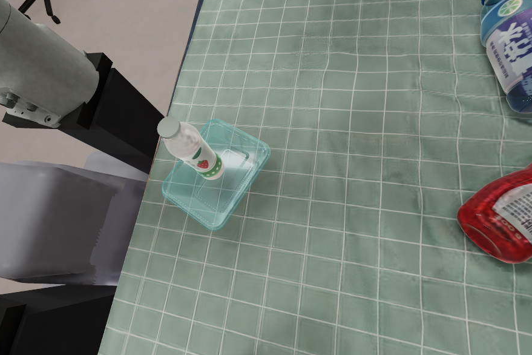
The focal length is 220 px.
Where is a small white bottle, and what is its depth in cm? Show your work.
Pixel: (195, 154)
Endpoints: (180, 158), (201, 137)
Apparent size = √((201 − 180)² + (158 − 137)²) = 30 px
True size ≈ 3.1 cm
Distance = focal length × true size ÷ apparent size = 220 × 3.1 ÷ 30 = 22.7 cm
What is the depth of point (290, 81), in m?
0.394
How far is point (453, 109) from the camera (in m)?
0.326
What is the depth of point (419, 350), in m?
0.260
